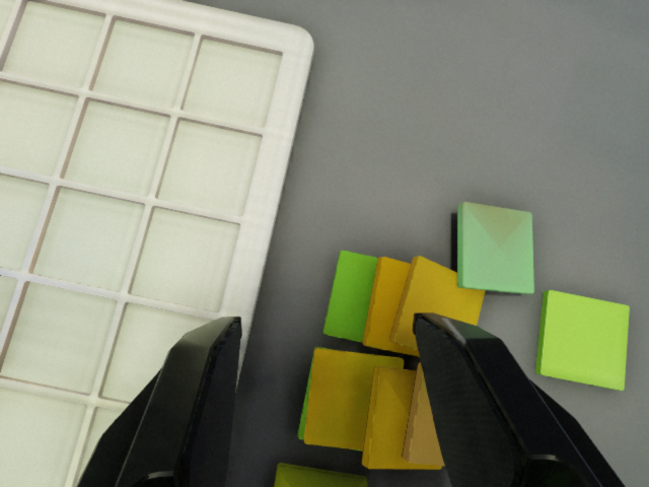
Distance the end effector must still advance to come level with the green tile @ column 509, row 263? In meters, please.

0.030 m.

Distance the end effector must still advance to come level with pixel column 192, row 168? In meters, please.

0.049 m.

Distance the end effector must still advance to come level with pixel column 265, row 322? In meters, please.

0.025 m.

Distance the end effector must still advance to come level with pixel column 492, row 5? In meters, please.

0.088 m.

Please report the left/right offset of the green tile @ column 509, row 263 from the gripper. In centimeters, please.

5.8 cm to the right.

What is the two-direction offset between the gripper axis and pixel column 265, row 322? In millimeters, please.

19 mm to the left, 15 mm down.

